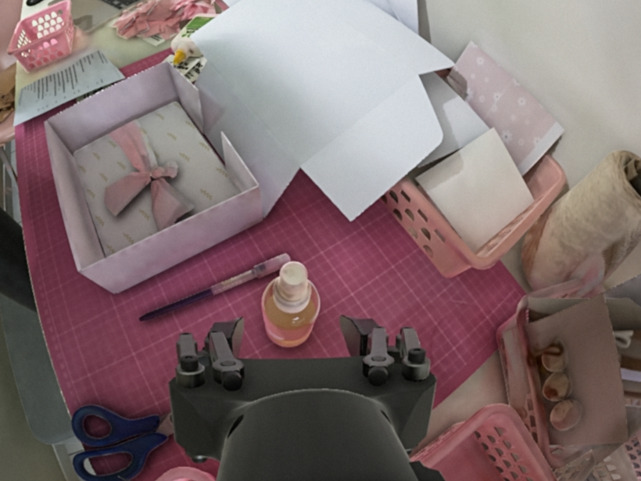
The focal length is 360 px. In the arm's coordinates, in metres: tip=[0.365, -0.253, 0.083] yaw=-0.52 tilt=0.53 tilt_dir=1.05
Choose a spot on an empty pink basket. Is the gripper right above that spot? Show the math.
Empty pink basket: at (459, 451)
Where the gripper would land: (290, 332)
Gap right in the picture ≈ 0.146 m
Gap up in the picture ≈ -0.117 m
Picture right, in the arm's axes = (cos(yaw), sin(yaw)) = (cos(-0.52), sin(-0.52)) = (0.868, -0.497)
Picture up, in the arm's axes = (-sin(yaw), cos(yaw)) = (0.497, 0.868)
Move = gap right · picture right + gap up · picture up = 0.146 · (0.868, -0.497) + (-0.117) · (0.497, 0.868) = (0.069, -0.174) m
New position = tip + move = (0.365, -0.253) + (0.069, -0.174) = (0.434, -0.427) m
Distance to move = √(0.069² + (-0.174)²) = 0.187 m
Lined up (within 0.02 m)? 0.187 ≥ 0.02, so no
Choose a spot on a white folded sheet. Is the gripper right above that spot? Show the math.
White folded sheet: at (291, 81)
Where the gripper would land: (290, 332)
Gap right in the picture ≈ 0.011 m
Gap up in the picture ≈ 0.251 m
Picture right, in the arm's axes = (cos(yaw), sin(yaw)) = (cos(-0.52), sin(-0.52)) = (0.868, -0.497)
Picture up, in the arm's axes = (-sin(yaw), cos(yaw)) = (0.497, 0.868)
Move = gap right · picture right + gap up · picture up = 0.011 · (0.868, -0.497) + 0.251 · (0.497, 0.868) = (0.134, 0.212) m
New position = tip + move = (0.365, -0.253) + (0.134, 0.212) = (0.499, -0.041) m
Distance to move = √(0.134² + 0.212²) = 0.251 m
Lined up (within 0.02 m)? 0.251 ≥ 0.02, so no
